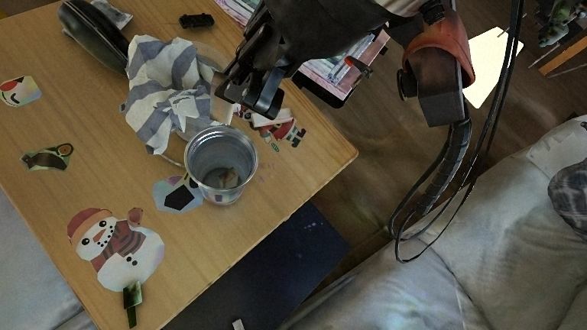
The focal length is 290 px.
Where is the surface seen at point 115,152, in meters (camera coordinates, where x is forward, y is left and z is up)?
(0.484, 0.293, 0.021)

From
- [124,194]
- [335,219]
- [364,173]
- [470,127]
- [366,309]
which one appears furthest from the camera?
[364,173]

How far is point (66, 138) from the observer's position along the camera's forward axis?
476 millimetres

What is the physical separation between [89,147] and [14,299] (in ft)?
2.11

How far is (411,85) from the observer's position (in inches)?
7.44

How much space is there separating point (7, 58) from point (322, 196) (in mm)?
1280

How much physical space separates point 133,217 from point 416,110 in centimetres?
187.7

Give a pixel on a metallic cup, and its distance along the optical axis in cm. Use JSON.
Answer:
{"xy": [199, 157], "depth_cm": 43.5}

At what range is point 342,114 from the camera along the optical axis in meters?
1.79

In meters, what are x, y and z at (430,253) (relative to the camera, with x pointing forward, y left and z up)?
(1.256, -0.586, -0.380)

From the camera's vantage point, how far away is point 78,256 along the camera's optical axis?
16.41 inches

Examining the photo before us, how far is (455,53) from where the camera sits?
0.546 ft

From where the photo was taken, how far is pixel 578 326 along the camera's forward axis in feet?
3.76

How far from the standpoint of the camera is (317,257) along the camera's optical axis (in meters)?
1.03

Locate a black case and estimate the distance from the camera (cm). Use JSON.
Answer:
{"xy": [95, 40], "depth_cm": 47.8}

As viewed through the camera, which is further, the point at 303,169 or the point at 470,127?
the point at 303,169

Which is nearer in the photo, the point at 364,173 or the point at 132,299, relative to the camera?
the point at 132,299

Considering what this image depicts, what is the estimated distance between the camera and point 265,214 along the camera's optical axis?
19.60 inches

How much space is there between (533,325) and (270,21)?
156.7 centimetres

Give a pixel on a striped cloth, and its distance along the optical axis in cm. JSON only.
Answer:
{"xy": [176, 71], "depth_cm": 42.8}
